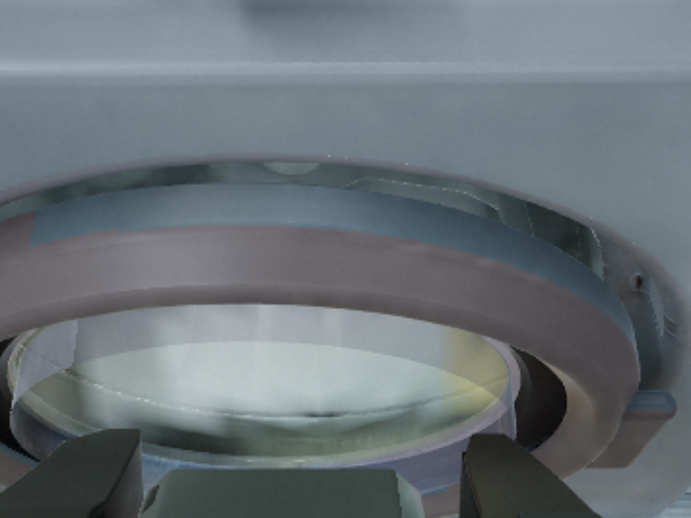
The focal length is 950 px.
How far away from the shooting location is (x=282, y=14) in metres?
0.195

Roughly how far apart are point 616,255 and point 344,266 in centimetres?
12.5

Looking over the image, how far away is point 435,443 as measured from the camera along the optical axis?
1.252 feet

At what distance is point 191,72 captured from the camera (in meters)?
0.193

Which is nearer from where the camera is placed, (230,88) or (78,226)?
(230,88)

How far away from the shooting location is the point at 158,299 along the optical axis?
0.224 meters

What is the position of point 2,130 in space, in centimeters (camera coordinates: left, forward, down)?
(7.5, 20.6, -2.8)

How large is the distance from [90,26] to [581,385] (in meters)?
0.165

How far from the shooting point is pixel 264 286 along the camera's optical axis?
0.222 m

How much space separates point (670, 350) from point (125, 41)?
0.683ft

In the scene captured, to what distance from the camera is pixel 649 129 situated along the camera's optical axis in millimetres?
208

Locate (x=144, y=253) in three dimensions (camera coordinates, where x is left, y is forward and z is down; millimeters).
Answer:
(47, 222, -1)

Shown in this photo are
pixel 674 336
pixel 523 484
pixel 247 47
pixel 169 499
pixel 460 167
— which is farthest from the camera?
pixel 674 336

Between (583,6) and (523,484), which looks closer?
(523,484)

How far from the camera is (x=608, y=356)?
0.270m

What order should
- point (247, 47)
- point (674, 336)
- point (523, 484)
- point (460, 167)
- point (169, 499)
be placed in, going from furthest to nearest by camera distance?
1. point (674, 336)
2. point (460, 167)
3. point (247, 47)
4. point (523, 484)
5. point (169, 499)

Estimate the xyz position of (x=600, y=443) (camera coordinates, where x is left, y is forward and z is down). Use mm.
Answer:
(-85, 317, 61)

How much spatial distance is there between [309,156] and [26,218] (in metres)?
0.075

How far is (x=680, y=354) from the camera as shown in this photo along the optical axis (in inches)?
12.30

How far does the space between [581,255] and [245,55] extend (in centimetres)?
20.5

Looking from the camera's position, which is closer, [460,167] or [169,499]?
[169,499]

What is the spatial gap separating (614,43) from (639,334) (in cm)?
17.4

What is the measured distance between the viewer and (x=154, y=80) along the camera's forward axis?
0.193m
